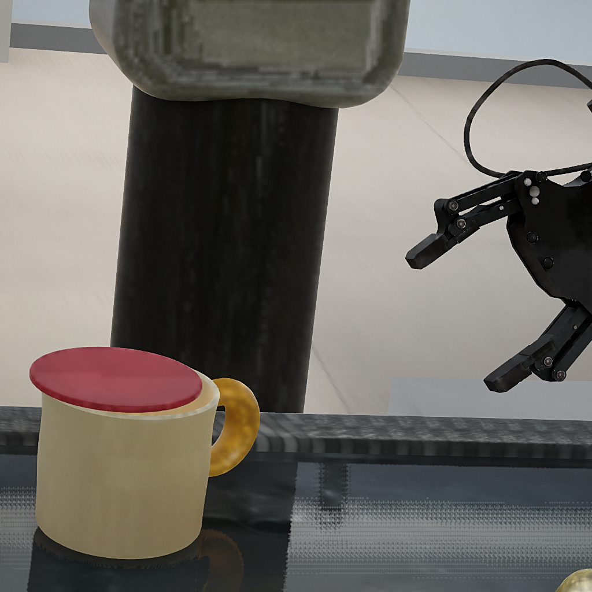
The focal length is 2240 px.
Input: What's the distance from my viewpoint to the spot at pixel (277, 178)? [centimetres]
Output: 136.3
Input: How far are the red round coaster seen at (139, 393) and the spot at pixel (398, 9) from each other? [centimetres]
Output: 33.0
Input: What's the distance to the cream mug seen at (108, 462) from the camera position? [centimetres]
Output: 112.4
Input: Estimate the distance from the camera to the red round coaster seen at (139, 393). [centimetres]
Output: 113.6
Input: I need to know if the spot at pixel (543, 273) is closer than 200 cm to the camera. Write 1 for yes and 0 for no.
Output: 1
Input: From the camera, how far is the spot at pixel (100, 5)? [centimetres]
Output: 136.4
